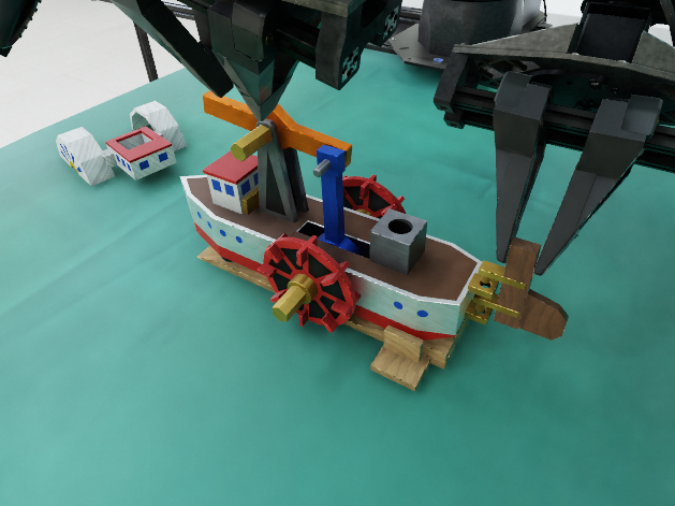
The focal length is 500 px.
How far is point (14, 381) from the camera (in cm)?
31.6
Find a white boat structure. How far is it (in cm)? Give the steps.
Pixel: (131, 150)
Endpoints: (70, 166), (180, 128)
Apparent span = √((180 - 70)² + (166 - 128)²) = 116 px
True span ≈ 11.4 cm
Depth = focal length × true span / apparent span = 500 × 11.4 / 116 = 49.1 cm
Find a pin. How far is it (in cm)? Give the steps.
Pixel: (261, 138)
Endpoints: (233, 156), (269, 130)
Apparent span = √((269 - 233)² + (156 - 130)²) = 44 px
True span ≈ 2.8 cm
Depth = focal length × true span / apparent span = 500 × 2.8 / 44 = 31.8 cm
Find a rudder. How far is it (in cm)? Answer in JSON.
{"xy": [511, 302], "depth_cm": 28.1}
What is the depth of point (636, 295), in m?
0.351
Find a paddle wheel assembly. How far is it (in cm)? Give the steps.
Pixel: (308, 290)
Endpoints: (265, 251), (348, 319)
Apparent span = √((348 - 265)² + (319 - 251)²) = 107 px
True span ≈ 6.8 cm
Depth = focal length × true span / apparent span = 500 × 6.8 / 107 = 31.8 cm
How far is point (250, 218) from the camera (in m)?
0.354
